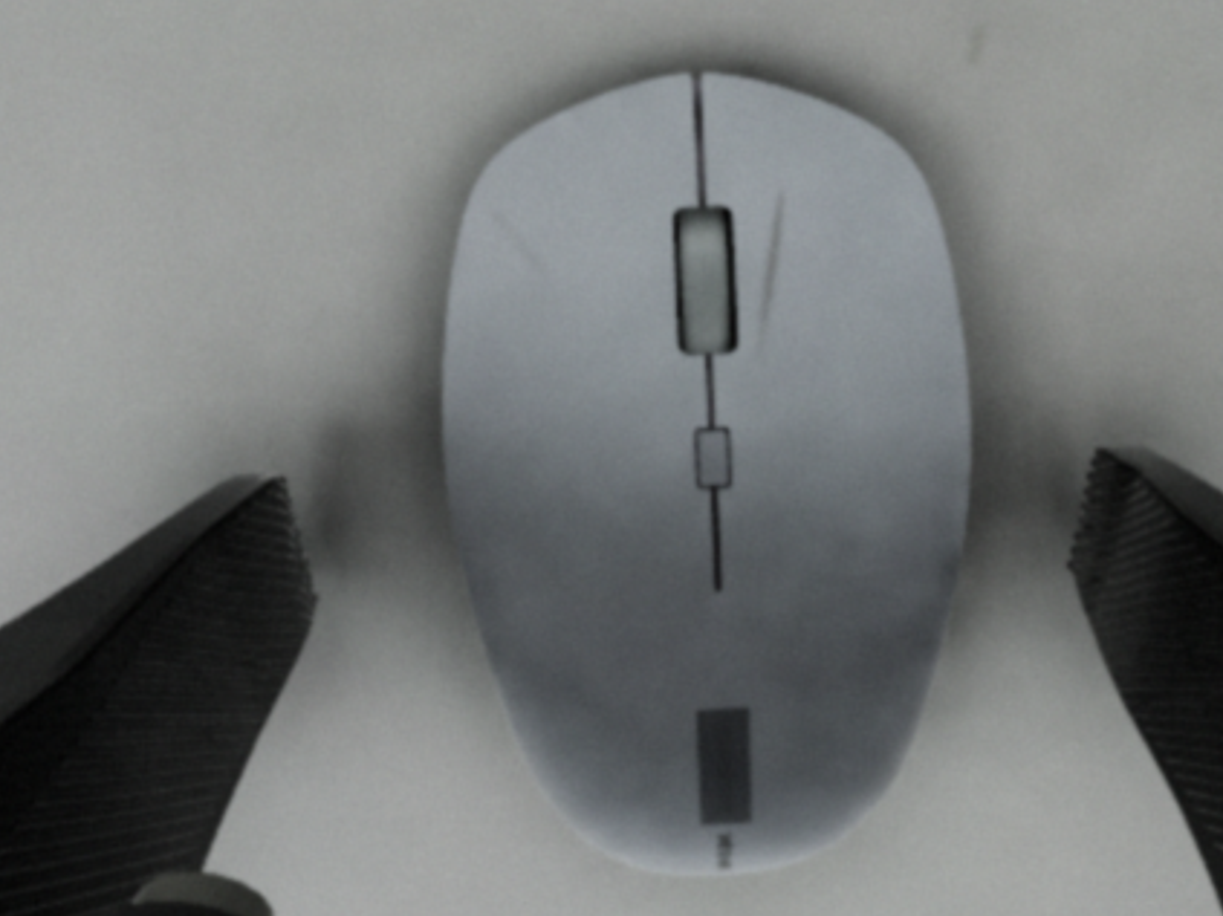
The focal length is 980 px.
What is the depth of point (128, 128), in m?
0.119
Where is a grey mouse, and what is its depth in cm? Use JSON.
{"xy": [654, 411], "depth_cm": 10.3}
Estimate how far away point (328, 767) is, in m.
0.142
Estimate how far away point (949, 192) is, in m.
0.127
